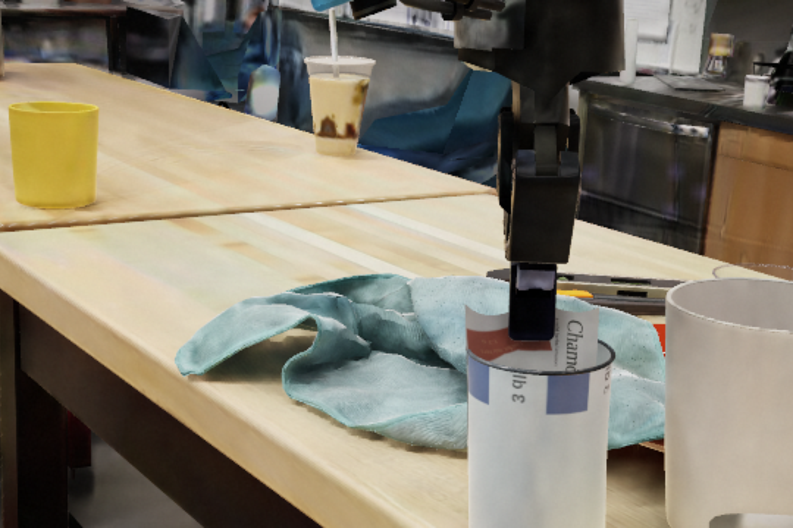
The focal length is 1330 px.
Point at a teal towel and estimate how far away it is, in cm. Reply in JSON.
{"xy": [366, 349], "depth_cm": 90.4}
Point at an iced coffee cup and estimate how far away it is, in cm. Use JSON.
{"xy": [339, 128], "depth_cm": 177.1}
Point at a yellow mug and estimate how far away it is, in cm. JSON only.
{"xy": [68, 147], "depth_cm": 134.4}
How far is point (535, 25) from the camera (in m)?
0.562
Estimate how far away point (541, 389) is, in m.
0.594
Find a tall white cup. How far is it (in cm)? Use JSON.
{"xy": [764, 451], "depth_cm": 60.7}
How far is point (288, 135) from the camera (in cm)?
195.7
